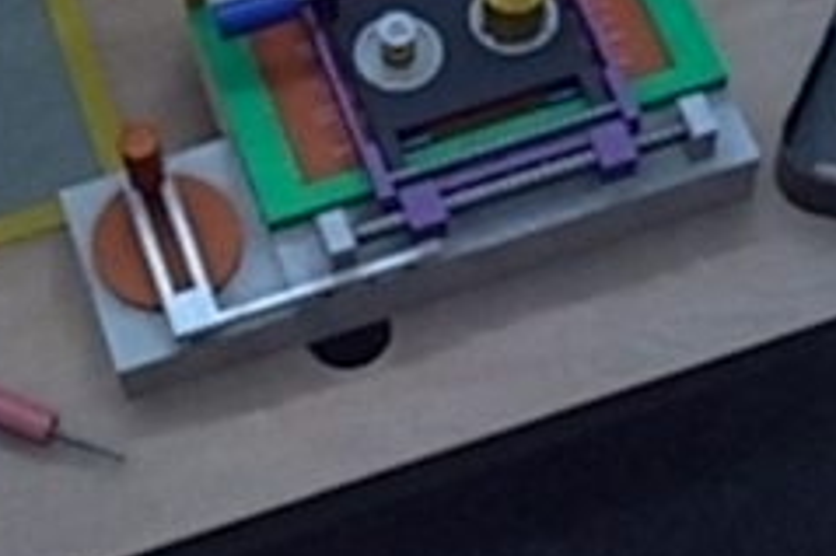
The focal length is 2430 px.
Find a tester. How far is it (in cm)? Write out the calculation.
Pixel: (316, 260)
Edges: (63, 205), (691, 1)
Span in pixels = √((691 − 63)² + (205 − 1)²) = 660 px
Real span ≈ 37.0 cm
Distance from the camera = focal length × real span / span in pixels = 2430 × 37.0 / 660 = 136.2 cm
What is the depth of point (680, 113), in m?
1.316
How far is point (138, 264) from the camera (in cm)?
132.7
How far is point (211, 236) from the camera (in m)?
1.332
